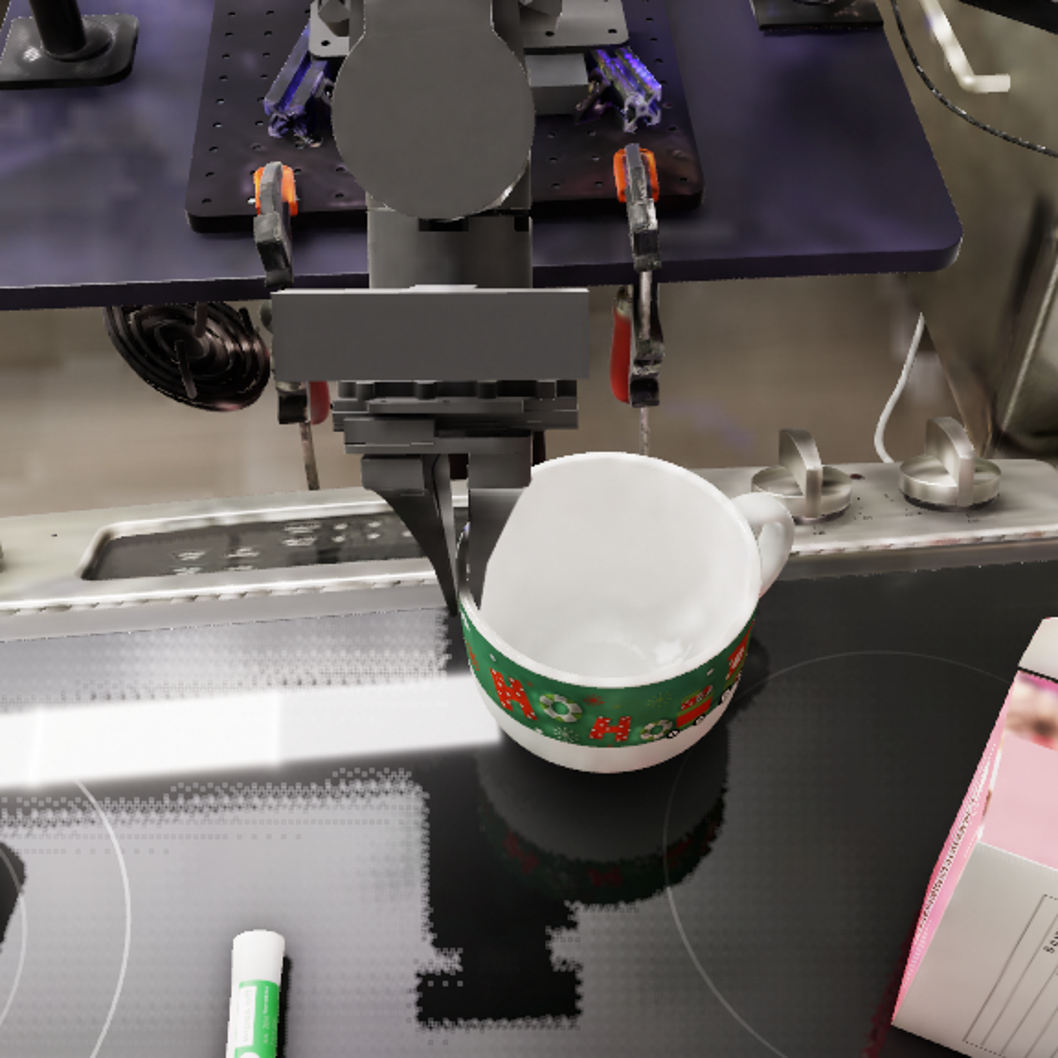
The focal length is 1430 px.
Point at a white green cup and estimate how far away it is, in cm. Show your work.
Position in the image: (601, 540)
Edges: (552, 762), (653, 459)
Size in the image = √((653 - 552)² + (762 - 459)²) = 319 px
Physical size ≈ 13.3 cm
Distance = focal length · physical size / size in the image = 1430 · 13.3 / 319 = 59.6 cm
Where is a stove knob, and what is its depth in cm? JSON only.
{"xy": [970, 478], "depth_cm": 70.8}
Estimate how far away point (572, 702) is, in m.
0.536
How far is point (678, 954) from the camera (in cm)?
55.5
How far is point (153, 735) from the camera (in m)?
0.612
